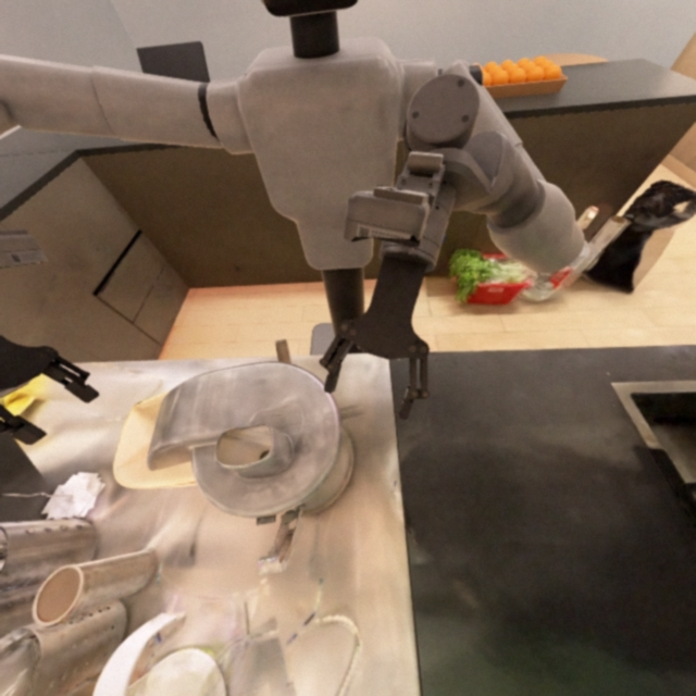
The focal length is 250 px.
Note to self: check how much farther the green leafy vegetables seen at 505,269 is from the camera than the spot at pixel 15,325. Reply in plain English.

57.3 cm behind.

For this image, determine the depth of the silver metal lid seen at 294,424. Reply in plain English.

33.5 cm or so.

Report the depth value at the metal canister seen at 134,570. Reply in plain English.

The depth is 43.3 cm.

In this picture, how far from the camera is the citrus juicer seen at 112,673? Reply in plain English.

Somewhere near 30.3 cm.

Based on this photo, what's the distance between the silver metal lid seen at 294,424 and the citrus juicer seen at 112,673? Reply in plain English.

Roughly 35.8 cm in a straight line.

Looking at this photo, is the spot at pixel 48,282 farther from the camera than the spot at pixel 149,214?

No.

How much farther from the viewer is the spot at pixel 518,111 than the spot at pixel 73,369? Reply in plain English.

About 83.0 cm.

